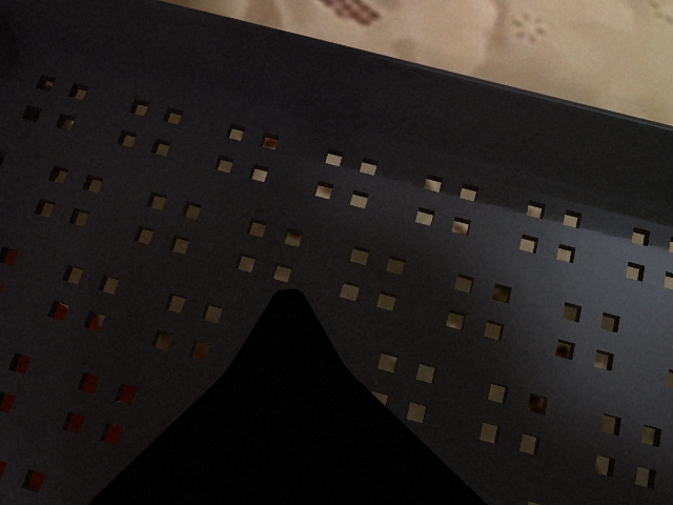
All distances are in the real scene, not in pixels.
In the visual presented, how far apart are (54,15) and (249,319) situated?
0.270 ft

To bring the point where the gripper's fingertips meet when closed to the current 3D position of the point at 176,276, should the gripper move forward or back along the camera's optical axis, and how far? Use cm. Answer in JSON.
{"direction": "forward", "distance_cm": 2.9}

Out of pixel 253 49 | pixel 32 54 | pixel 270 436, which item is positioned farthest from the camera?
pixel 32 54

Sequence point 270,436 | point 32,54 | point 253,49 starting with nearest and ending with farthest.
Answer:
point 270,436 < point 253,49 < point 32,54

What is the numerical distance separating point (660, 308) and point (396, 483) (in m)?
0.11

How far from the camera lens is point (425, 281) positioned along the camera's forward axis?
0.15m

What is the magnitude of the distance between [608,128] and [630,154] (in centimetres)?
1.0

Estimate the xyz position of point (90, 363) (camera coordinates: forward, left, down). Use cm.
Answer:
(14.2, 5.3, 2.4)

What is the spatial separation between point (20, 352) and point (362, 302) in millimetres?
76

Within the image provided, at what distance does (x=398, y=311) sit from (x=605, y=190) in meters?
0.06

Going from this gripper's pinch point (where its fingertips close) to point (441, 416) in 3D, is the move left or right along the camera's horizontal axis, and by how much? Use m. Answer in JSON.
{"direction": "right", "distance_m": 0.031}

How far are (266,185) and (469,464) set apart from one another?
0.08 m

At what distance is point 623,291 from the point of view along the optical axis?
0.15 meters

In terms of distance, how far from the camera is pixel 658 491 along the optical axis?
0.14 m

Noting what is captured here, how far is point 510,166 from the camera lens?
0.501 ft

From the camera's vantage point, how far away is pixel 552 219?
0.495 feet

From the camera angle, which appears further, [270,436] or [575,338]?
[575,338]

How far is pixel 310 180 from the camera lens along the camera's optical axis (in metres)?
0.15

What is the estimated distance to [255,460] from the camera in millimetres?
61

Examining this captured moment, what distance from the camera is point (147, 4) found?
13.4 cm

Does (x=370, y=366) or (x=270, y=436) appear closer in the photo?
(x=270, y=436)

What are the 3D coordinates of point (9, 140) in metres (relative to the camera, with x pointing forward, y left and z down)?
(0.156, 0.078, -0.027)

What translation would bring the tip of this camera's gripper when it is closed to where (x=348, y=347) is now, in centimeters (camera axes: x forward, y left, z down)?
(2.5, -1.1, 0.9)

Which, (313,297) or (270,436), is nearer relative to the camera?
(270,436)

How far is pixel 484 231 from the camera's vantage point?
15.0cm

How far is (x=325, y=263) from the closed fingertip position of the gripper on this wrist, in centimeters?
3.2

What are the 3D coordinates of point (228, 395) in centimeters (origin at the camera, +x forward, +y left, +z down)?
(7.4, 1.2, 1.6)
